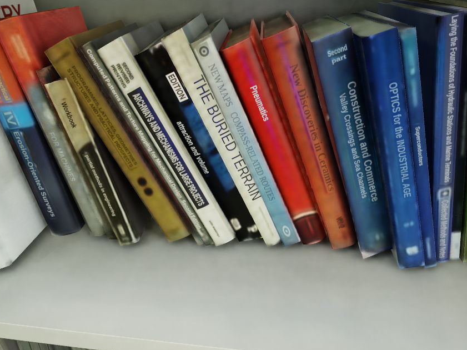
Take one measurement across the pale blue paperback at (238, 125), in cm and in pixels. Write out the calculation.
True span ≈ 19.9 cm
Opposite edges: (205, 27), (270, 217)
Span in the image = √((270 - 205)² + (217 - 27)²) = 201 px
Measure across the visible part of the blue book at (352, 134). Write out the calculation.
True span ≈ 24.7 cm
Opposite edges: (323, 16), (381, 252)
Span in the image = √((381 - 323)² + (252 - 16)²) = 243 px
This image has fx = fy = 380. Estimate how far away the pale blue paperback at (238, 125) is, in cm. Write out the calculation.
Distance = focal length · true span / span in the image = 380 · 19.9 / 201 = 37.6 cm
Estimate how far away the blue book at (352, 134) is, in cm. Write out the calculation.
Distance = focal length · true span / span in the image = 380 · 24.7 / 243 = 38.6 cm
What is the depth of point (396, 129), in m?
0.316
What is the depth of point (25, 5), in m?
0.461
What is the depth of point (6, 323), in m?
0.345
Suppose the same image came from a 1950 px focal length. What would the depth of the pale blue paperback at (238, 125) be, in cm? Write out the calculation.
Distance = focal length · true span / span in the image = 1950 · 19.9 / 201 = 193.1 cm
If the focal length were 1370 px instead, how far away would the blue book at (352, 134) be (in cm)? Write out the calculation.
Distance = focal length · true span / span in the image = 1370 · 24.7 / 243 = 139.3 cm
